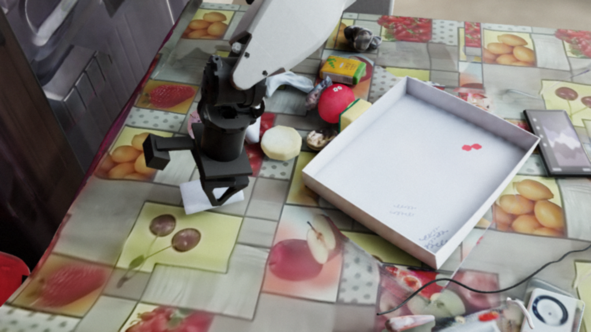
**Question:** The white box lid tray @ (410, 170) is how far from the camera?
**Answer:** 35.3 in

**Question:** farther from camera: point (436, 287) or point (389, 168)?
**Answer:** Point (389, 168)

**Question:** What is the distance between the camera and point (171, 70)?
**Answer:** 43.1 in

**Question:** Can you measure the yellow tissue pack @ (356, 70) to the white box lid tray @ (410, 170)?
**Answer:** 9.9 in

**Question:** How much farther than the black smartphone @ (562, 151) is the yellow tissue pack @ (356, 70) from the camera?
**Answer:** 5.8 in

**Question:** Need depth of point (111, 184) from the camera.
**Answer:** 35.2 in

